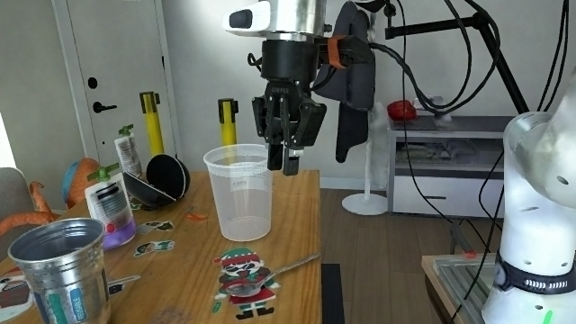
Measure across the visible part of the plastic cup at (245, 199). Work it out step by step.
True size ≈ 17.0 cm
Endpoints: (233, 145), (254, 240)
Size in the image = √((254 - 233)² + (240 - 145)²) = 97 px
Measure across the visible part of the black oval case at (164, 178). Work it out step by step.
True size ≈ 12.0 cm
Endpoints: (131, 195), (186, 168)
Size in the image = √((186 - 131)² + (195 - 168)²) = 61 px
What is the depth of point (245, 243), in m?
0.659
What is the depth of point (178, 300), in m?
0.530
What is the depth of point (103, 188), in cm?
64.5
